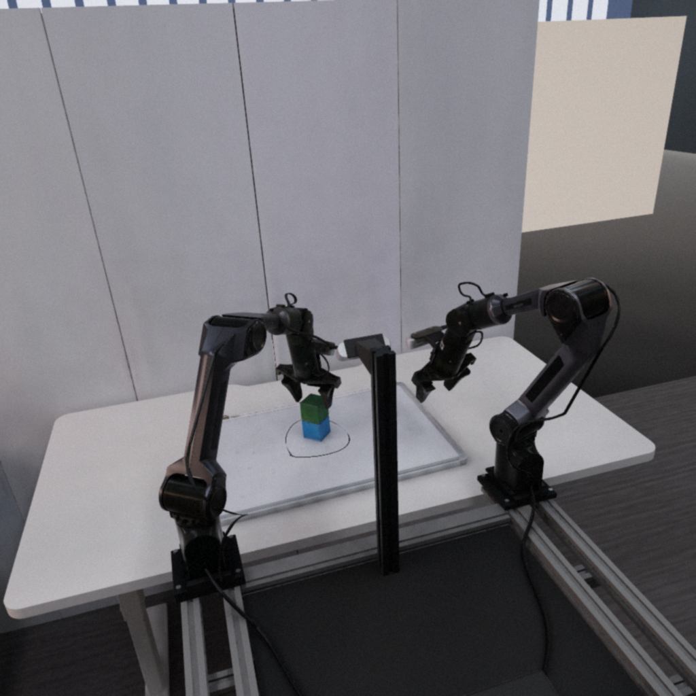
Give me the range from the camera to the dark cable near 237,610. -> 3.1ft
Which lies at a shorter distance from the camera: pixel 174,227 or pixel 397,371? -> pixel 174,227
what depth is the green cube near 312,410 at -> 4.6ft
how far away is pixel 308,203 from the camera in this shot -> 5.3ft
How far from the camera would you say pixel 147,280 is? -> 5.2ft
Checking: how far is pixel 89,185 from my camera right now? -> 4.7ft
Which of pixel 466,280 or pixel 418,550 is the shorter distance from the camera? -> pixel 418,550
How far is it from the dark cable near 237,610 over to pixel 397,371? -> 3.2ft
